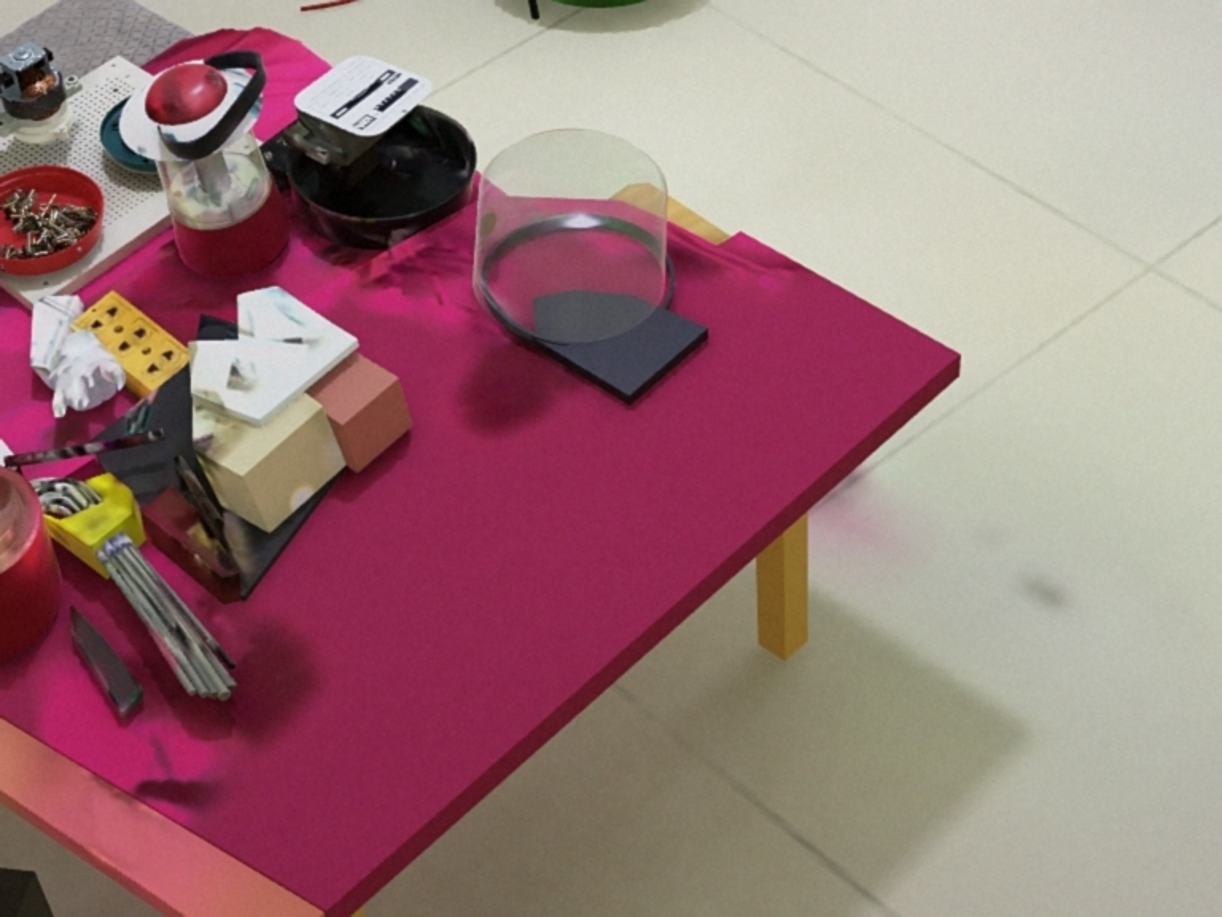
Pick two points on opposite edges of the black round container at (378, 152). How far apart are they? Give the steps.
True size: about 17.3 cm
Edges: (298, 214), (435, 109)
Size in the image = sqrt((435 - 298)^2 + (214 - 109)^2) = 173 px
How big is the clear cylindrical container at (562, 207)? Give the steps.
True size: about 24.9 cm
Edges: (541, 132), (614, 396)
Size in the image = sqrt((614 - 541)^2 + (396 - 132)^2) = 274 px
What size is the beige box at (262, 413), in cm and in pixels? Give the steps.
True size: about 17.1 cm
Edges: (202, 466), (353, 337)
Size in the image = sqrt((353 - 202)^2 + (466 - 337)^2) = 199 px
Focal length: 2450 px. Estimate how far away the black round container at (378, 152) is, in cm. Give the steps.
Distance from the camera = focal length * true size / size in the image = 2450 * 17.3 / 173 = 245.0 cm
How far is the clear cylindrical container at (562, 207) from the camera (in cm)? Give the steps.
Distance from the camera = focal length * true size / size in the image = 2450 * 24.9 / 274 = 222.6 cm
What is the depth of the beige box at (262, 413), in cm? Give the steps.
Distance from the camera = focal length * true size / size in the image = 2450 * 17.1 / 199 = 210.5 cm
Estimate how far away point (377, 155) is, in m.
2.388
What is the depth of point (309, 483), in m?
2.037
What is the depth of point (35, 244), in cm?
228.9
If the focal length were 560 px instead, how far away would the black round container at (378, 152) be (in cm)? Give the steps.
Distance from the camera = focal length * true size / size in the image = 560 * 17.3 / 173 = 56.0 cm
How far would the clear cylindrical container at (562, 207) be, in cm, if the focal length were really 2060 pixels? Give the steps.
Distance from the camera = focal length * true size / size in the image = 2060 * 24.9 / 274 = 187.2 cm
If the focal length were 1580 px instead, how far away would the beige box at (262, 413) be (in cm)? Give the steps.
Distance from the camera = focal length * true size / size in the image = 1580 * 17.1 / 199 = 135.8 cm
